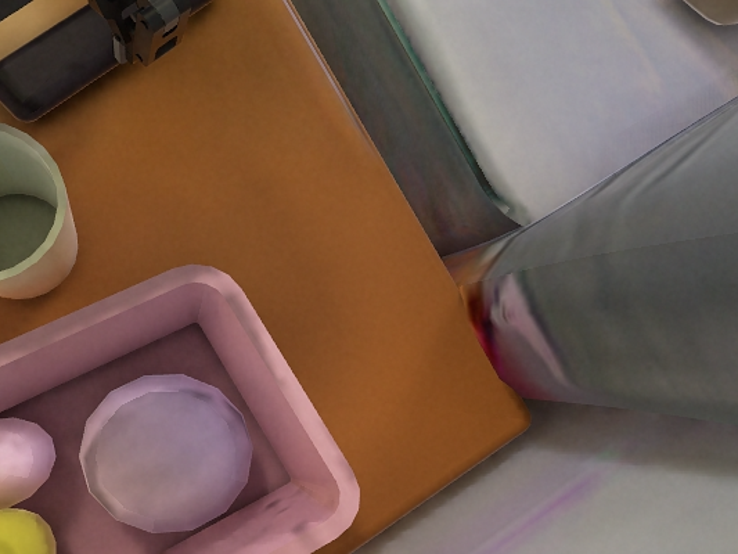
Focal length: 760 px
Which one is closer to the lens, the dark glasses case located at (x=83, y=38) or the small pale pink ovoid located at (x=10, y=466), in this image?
the small pale pink ovoid
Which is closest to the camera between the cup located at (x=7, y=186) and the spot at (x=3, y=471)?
the spot at (x=3, y=471)
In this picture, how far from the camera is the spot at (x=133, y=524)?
391 millimetres
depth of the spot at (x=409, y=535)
500 millimetres
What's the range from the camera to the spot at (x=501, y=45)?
537 millimetres
